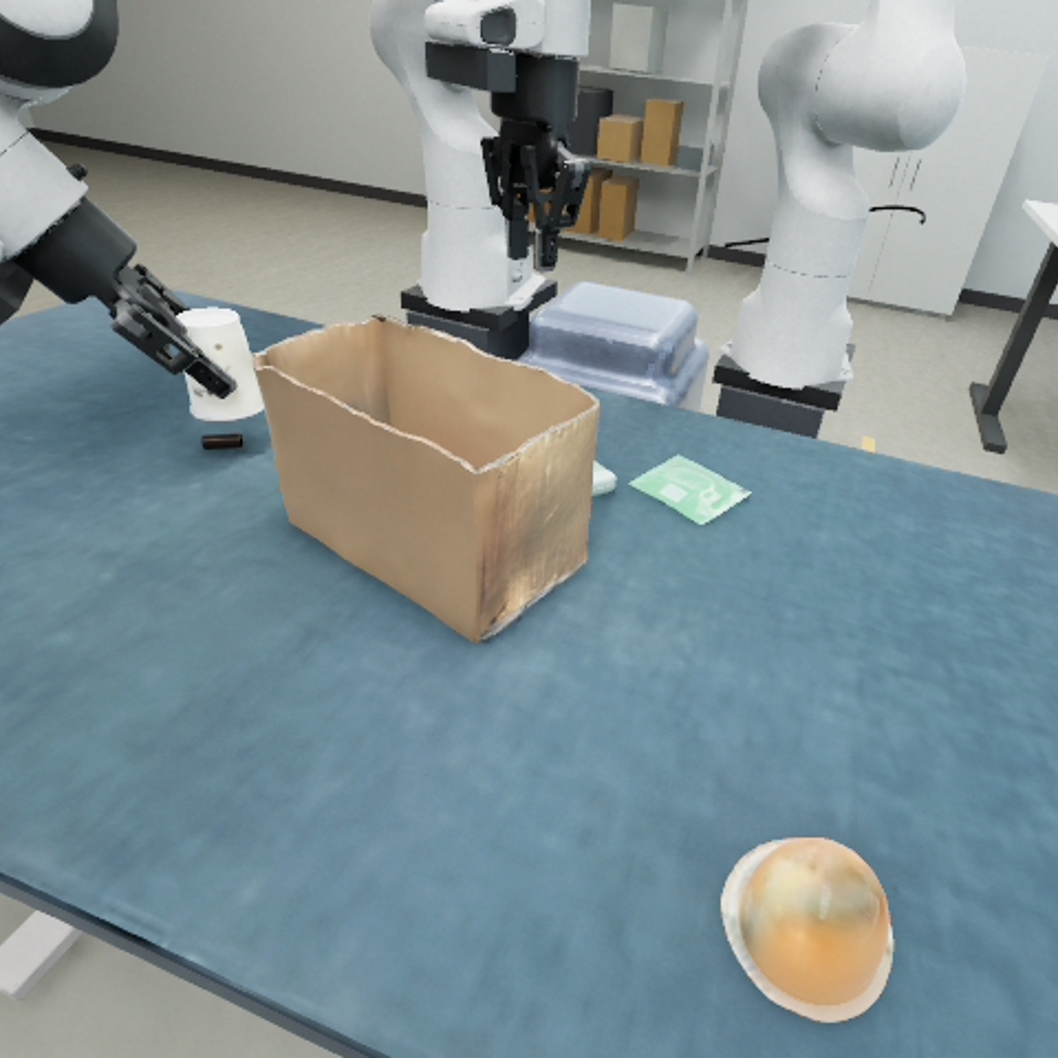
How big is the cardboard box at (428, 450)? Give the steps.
Real size ≈ 29.7 cm
Edge pixels: (269, 347), (586, 553)
Apparent size = sqrt((586 - 269)^2 + (553 - 347)^2) = 378 px
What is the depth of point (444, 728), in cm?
45.4
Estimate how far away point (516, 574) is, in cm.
52.2
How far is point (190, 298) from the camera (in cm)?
102.4
